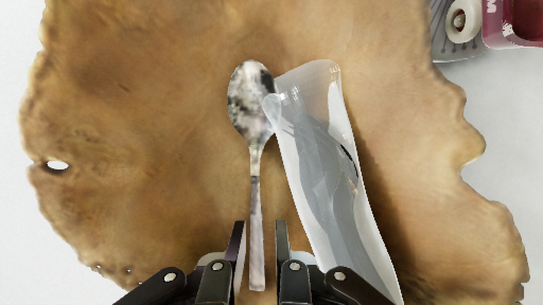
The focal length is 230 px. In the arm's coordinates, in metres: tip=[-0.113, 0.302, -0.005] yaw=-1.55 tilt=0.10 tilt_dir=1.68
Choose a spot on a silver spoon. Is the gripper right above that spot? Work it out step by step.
Silver spoon: pixel (260, 129)
Spot straight below the gripper: (265, 212)
Offset right in the image ≈ -0.003 m
Offset up in the image ≈ 0.063 m
Image right, in the arm's axes = (cos(yaw), sin(yaw)) = (cos(-1.55), sin(-1.55)) = (0.021, -1.000)
Image up, in the arm's axes = (-sin(yaw), cos(yaw)) = (1.000, 0.021)
Move = offset right × image right + offset up × image up = -0.003 × (0.021, -1.000) + 0.063 × (1.000, 0.021) = (0.063, 0.004) m
Target = tip + move = (-0.113, 0.302) + (0.063, 0.004) = (-0.050, 0.306) m
Distance to move = √(0.063² + 0.004²) = 0.063 m
Lined up (within 0.02 m)? 0.063 ≥ 0.02, so no
